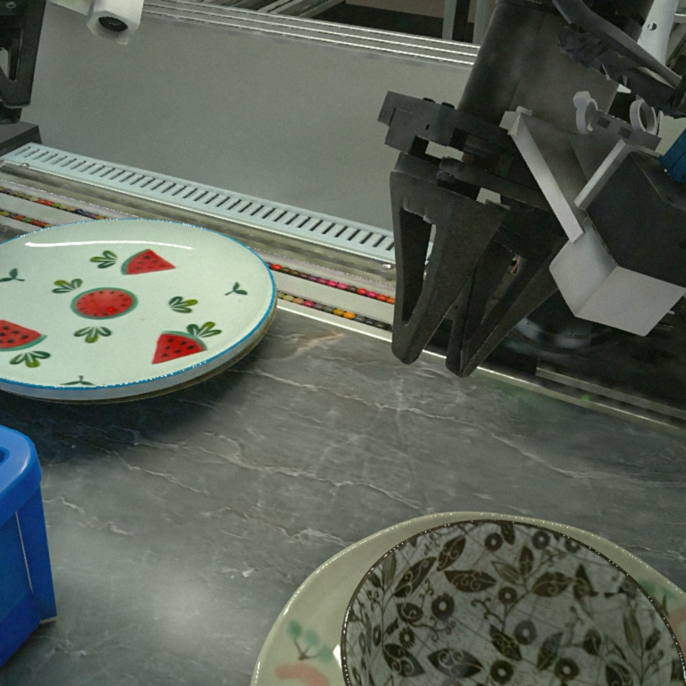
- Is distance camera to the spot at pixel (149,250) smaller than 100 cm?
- Yes.
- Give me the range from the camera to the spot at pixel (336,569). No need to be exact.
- 38 cm.
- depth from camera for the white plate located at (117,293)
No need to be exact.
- 56 cm.
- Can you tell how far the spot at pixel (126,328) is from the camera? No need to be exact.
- 53 cm.
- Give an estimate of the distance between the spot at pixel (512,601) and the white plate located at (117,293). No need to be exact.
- 33 cm.
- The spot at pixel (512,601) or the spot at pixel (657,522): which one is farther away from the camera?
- The spot at pixel (657,522).
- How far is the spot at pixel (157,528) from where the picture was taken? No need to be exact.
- 43 cm.
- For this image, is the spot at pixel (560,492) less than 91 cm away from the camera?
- Yes.
